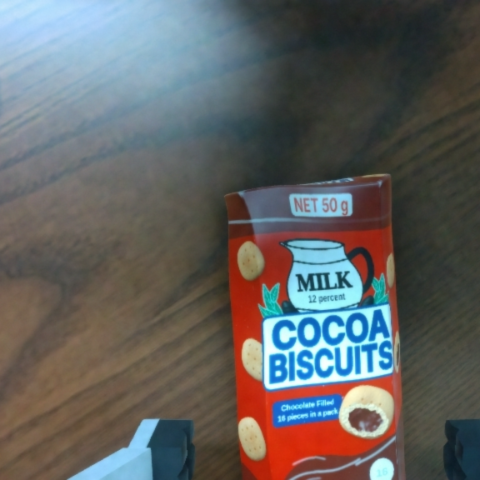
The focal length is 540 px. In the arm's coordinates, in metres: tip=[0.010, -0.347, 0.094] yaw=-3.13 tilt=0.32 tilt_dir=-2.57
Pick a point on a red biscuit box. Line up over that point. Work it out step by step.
Red biscuit box: at (294, 387)
Spot straight below the gripper: (279, 385)
Gap right in the image: about 0.007 m
Gap up in the image: about -0.001 m
Image right, in the arm's axes = (cos(yaw), sin(yaw)) = (cos(-3.13), sin(-3.13)) = (-1.000, -0.012)
Image up, in the arm's axes = (-sin(yaw), cos(yaw)) = (0.012, -1.000)
Move = gap right * image right + gap up * image up = 0.007 * (-1.000, -0.012) + (-0.001) * (0.012, -1.000) = (-0.007, 0.001) m
Target = tip + move = (0.010, -0.347) + (-0.007, 0.001) = (0.003, -0.346) m
Distance to move = sqrt((-0.007)^2 + 0.001^2) = 0.007 m
Lined up already (within 0.02 m)? 0.007 < 0.02, so yes
